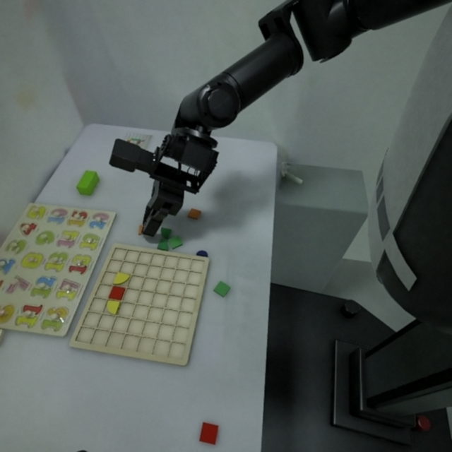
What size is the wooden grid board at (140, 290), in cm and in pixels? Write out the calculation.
Physical size: about 23.0 cm
Edges: (130, 357), (148, 248)
Apparent size = sqrt((148 - 130)^2 + (357 - 248)^2) = 110 px
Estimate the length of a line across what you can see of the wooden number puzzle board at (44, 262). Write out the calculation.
Physical size: about 29.9 cm
Edges: (17, 331), (68, 206)
Apparent size = sqrt((68 - 17)^2 + (331 - 206)^2) = 135 px
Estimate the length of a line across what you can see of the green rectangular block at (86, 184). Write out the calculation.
Physical size: about 7.2 cm
Edges: (81, 194), (94, 170)
Apparent size = sqrt((94 - 81)^2 + (194 - 170)^2) = 27 px
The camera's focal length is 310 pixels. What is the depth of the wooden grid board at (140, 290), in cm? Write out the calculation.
Distance from the camera = focal length * physical size / apparent size = 310 * 23.0 / 110 = 64.8 cm
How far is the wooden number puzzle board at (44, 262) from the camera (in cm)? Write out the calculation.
Distance from the camera = focal length * physical size / apparent size = 310 * 29.9 / 135 = 68.7 cm
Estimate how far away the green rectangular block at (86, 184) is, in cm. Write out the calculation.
Distance from the camera = focal length * physical size / apparent size = 310 * 7.2 / 27 = 82.7 cm
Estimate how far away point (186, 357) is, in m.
0.56
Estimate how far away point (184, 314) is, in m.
0.61
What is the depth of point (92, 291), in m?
0.64
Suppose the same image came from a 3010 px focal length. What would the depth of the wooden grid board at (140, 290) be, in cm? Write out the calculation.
Distance from the camera = focal length * physical size / apparent size = 3010 * 23.0 / 110 = 629.4 cm
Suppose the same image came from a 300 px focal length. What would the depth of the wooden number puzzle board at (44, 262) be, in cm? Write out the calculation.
Distance from the camera = focal length * physical size / apparent size = 300 * 29.9 / 135 = 66.4 cm
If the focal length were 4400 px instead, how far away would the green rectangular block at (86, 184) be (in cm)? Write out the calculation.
Distance from the camera = focal length * physical size / apparent size = 4400 * 7.2 / 27 = 1173.3 cm
